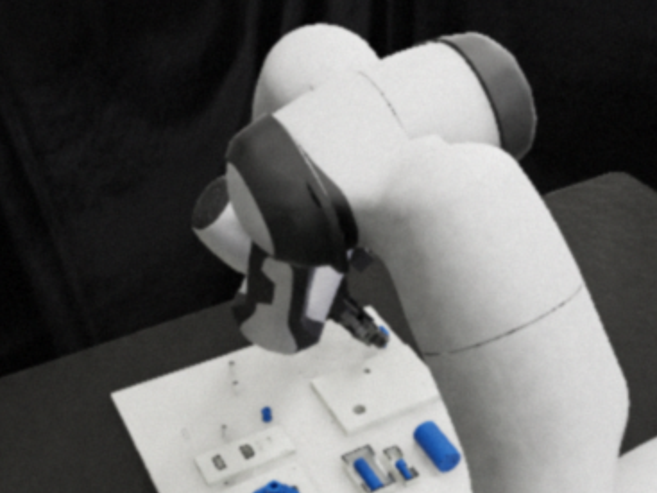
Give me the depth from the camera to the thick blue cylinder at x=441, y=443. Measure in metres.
1.085
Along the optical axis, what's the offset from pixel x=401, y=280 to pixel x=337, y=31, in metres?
0.147
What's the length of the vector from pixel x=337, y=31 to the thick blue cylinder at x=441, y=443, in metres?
0.570
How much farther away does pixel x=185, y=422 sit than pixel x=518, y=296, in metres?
0.657
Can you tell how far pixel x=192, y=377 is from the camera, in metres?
1.237
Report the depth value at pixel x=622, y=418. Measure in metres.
0.533
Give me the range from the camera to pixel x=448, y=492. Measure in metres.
1.066
